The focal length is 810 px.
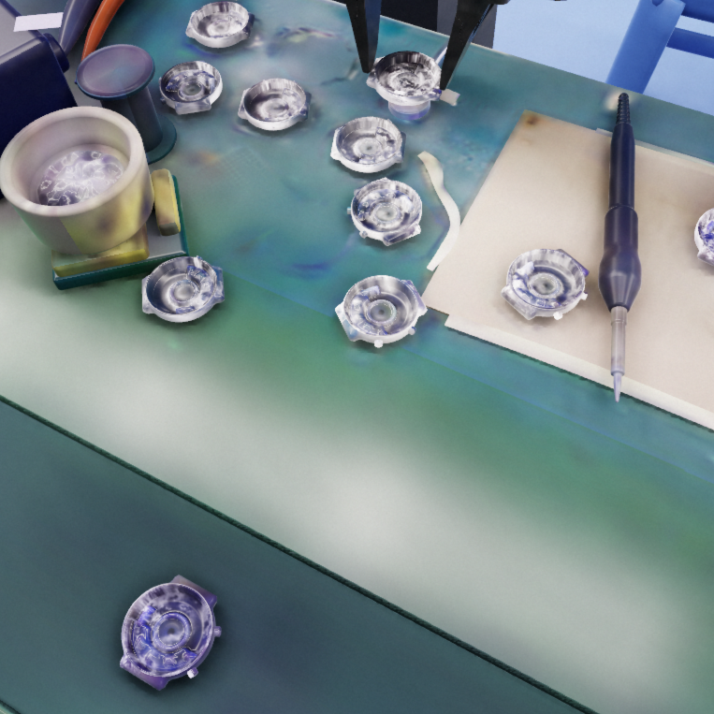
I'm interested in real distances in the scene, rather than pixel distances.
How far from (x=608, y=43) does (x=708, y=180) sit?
1.121m

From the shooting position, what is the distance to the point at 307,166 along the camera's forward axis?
0.552 meters

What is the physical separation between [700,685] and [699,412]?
0.142m

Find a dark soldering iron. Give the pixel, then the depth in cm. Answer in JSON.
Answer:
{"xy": [619, 232], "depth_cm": 48.1}

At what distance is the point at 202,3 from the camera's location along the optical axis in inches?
25.49

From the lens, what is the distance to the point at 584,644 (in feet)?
1.267

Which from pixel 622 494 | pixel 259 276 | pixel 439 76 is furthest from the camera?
pixel 439 76

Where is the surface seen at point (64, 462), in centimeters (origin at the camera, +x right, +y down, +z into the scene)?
(-16.3, 5.9, 45.2)

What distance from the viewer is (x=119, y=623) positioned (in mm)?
405

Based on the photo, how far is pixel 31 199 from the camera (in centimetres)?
48.8

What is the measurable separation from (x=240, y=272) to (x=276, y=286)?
0.026m

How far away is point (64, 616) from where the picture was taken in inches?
16.08

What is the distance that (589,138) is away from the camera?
55.0cm

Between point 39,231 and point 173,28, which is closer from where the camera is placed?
point 39,231

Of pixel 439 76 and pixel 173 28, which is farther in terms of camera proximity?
pixel 173 28

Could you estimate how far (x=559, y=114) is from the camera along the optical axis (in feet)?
1.856

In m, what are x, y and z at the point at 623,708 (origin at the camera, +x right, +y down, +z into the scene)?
(0.122, 0.160, 0.371)

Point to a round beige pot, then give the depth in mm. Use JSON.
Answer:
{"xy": [93, 157], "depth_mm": 504}

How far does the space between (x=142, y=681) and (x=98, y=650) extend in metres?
0.028
